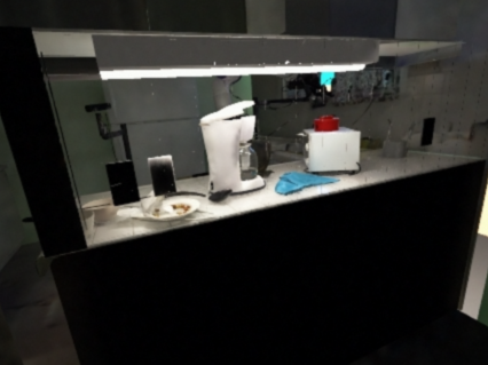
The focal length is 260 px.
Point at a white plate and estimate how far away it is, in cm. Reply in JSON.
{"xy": [162, 212], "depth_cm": 90.4}
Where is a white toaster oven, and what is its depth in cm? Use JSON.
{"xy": [332, 143], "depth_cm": 121.6}
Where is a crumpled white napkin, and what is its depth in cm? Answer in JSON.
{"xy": [151, 200], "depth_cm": 85.9}
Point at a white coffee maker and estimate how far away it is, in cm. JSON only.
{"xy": [213, 132], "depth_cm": 96.3}
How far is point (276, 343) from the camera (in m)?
1.084
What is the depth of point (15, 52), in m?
0.563
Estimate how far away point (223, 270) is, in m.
0.904
